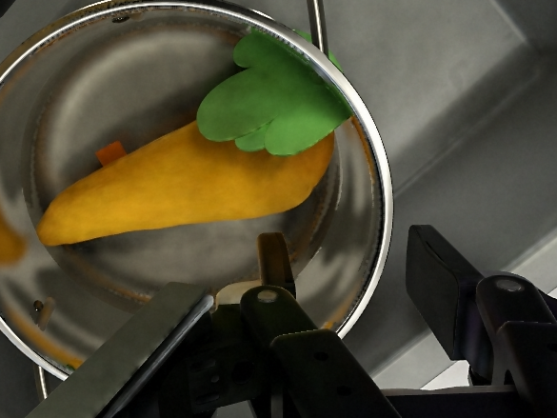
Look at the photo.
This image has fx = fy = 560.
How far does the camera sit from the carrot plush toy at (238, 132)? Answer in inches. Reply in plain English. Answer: The depth is 6.7 inches.
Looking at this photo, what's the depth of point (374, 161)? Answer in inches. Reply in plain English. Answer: Roughly 6.4 inches.
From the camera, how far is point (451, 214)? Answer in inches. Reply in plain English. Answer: The camera is 8.0 inches from point (451, 214).
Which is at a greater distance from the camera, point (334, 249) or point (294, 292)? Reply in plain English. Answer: Point (334, 249) is further away.
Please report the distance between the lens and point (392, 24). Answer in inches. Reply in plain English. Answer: I'd estimate 8.3 inches.
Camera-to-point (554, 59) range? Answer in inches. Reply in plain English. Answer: Close to 8.4 inches.
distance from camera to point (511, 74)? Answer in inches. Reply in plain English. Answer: I'd estimate 8.7 inches.
